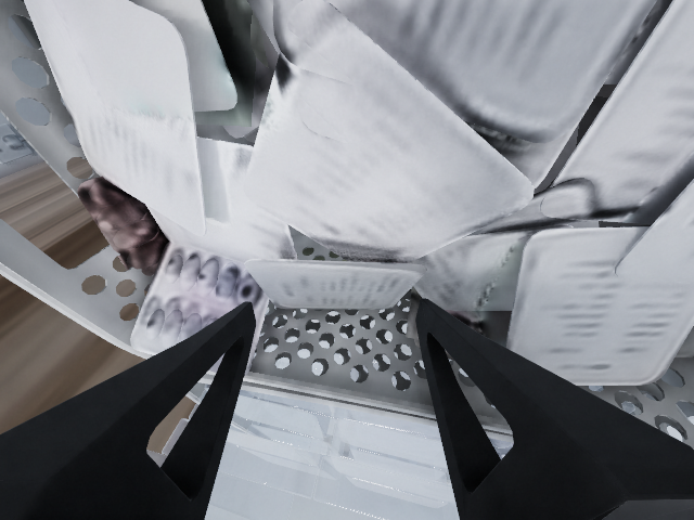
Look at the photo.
what is distance of the clear case at (422, 462) to the camera
(Unit: centimeters) Round it. Format: JSON
=> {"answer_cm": 12}
Is the white printed card at (318, 276) located more distant from the camera compared to the point at (371, 36)? Format: JSON
=> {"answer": true}
what is distance of the point at (209, 257) to the camera
(Unit: centimeters) Round it. Format: JSON
=> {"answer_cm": 13}
Is the point at (23, 388) or the point at (614, 352) the nearer one? Format: JSON
=> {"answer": "point at (614, 352)"}
Report the depth difference of the point at (90, 171) with respect to the point at (688, 310). (Unit: centimeters) Round it. Format: JSON
=> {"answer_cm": 56}
Find the distance between the point at (113, 82) and the camera. (Unit: centimeters) Round it. Format: JSON
=> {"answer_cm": 7}
Straight-line distance, the clear case at (422, 462) to the white printed card at (318, 276) (centimeters)? Round it. Format: JSON
=> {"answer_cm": 10}
How far is it from the point at (113, 82) over to the point at (688, 310) (centimeters)? Round it. Format: JSON
=> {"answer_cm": 20}
